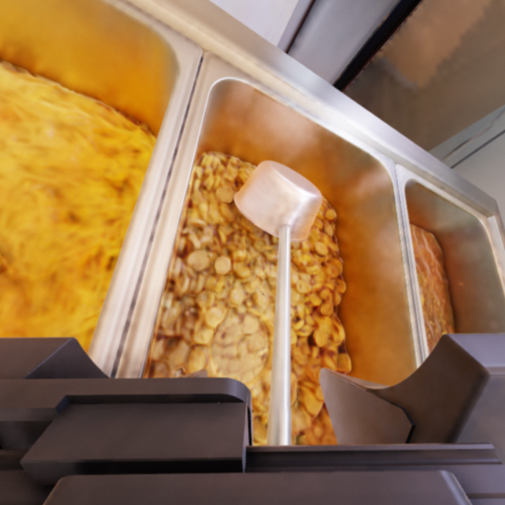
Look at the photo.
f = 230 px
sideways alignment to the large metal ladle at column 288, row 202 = Right 30 millimetres
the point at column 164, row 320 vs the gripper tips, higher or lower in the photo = Higher
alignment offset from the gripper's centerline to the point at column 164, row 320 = Left 120 millimetres, down 47 millimetres
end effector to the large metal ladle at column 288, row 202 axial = 171 millimetres
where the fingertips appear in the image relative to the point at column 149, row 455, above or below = Above
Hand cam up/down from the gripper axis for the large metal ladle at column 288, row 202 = Up
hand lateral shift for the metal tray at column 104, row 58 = Left 182 millimetres
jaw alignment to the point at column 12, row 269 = Left 246 millimetres, up 33 millimetres
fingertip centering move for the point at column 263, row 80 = Left 1 millimetre, up 224 millimetres
